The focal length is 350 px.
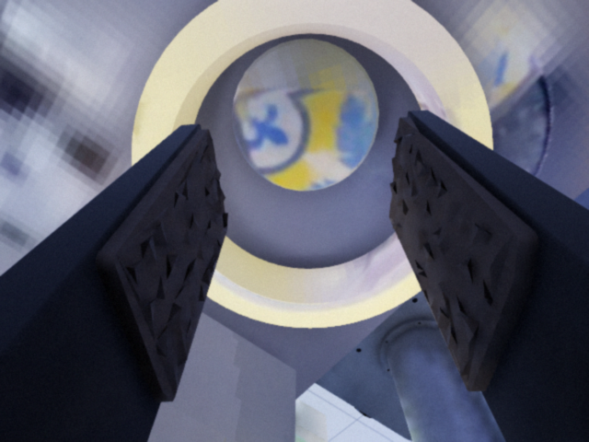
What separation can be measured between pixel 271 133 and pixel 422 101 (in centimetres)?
4.7

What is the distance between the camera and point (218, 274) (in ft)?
0.366

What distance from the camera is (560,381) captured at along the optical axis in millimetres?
31

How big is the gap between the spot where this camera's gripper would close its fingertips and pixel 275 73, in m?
0.039

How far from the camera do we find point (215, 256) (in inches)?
2.75

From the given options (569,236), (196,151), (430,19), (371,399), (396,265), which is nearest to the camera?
(569,236)

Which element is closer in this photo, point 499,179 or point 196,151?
point 499,179

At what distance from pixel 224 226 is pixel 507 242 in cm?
5.9

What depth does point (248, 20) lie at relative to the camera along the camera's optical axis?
84 mm

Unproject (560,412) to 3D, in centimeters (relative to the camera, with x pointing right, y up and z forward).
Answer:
(2.4, -1.7, 3.2)

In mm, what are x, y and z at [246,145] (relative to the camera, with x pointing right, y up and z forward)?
(-15, 23, 107)

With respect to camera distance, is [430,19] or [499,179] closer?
[499,179]

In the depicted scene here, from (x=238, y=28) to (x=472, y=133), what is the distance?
0.217ft

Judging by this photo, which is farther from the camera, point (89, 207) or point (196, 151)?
point (196, 151)

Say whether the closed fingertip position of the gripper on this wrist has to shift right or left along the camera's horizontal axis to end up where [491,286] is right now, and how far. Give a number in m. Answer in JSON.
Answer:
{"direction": "right", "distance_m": 0.019}

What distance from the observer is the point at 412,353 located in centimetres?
74.8

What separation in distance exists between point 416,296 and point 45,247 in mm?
826

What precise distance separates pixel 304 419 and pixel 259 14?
4.627 ft

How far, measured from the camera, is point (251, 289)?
11.5 cm

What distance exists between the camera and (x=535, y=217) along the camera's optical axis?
34 mm

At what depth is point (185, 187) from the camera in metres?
0.055

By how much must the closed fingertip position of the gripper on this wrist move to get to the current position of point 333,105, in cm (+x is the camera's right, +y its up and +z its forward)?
(0.9, 2.4, 2.4)

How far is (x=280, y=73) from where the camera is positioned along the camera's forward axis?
0.099m

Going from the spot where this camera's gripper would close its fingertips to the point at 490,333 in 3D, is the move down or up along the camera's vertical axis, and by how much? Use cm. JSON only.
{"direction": "down", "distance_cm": 2.3}

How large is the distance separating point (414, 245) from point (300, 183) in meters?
0.054

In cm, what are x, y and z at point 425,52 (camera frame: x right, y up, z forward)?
(3.2, 4.1, 8.6)

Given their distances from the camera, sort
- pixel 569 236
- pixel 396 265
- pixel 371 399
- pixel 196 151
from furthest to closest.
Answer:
pixel 371 399 > pixel 396 265 > pixel 196 151 > pixel 569 236
